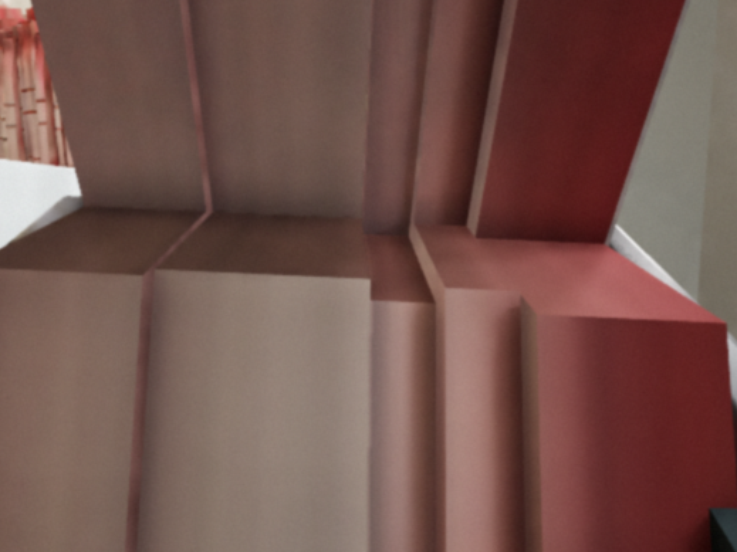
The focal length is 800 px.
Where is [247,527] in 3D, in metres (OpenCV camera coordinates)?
(-0.006, 0.012, 0.039)

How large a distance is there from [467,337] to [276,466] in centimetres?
1.2

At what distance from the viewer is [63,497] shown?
3.8 centimetres

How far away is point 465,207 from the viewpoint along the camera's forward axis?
0.061 meters

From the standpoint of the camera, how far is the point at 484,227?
0.193 feet

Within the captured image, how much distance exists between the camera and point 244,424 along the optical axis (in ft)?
0.132

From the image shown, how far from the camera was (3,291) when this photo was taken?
0.129 ft

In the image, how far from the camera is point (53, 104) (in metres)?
0.997

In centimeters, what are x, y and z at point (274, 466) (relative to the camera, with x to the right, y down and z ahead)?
(-0.5, 0.9, 4.0)

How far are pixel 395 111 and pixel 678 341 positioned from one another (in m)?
0.026

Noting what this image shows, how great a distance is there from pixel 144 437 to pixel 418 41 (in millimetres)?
31

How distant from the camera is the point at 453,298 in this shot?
0.144ft

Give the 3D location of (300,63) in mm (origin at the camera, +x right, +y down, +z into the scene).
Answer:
(-4, -14, 51)

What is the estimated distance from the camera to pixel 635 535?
0.039 metres

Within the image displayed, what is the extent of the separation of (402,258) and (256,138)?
13 millimetres

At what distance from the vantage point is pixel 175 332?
0.134 feet

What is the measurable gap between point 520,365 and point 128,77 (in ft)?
0.099
